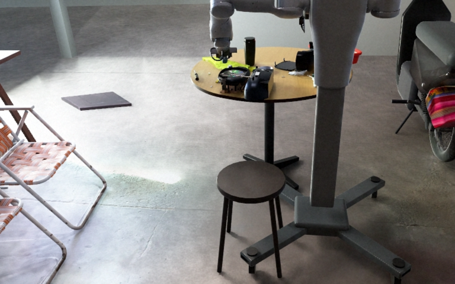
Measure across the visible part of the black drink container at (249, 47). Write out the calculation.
Physical span ≈ 17.3 cm
Opposite edges: (249, 36), (249, 65)
Apparent span = 65 - 36 = 29 px
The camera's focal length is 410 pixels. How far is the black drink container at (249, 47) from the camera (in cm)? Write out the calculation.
Depth = focal length * physical span / apparent span = 410 * 17.3 / 29 = 244.6 cm
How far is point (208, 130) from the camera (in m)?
3.42
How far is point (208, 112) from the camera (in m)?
3.75
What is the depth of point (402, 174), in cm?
272.1
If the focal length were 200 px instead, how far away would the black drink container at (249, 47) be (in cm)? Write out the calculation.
Depth = focal length * physical span / apparent span = 200 * 17.3 / 29 = 119.3 cm
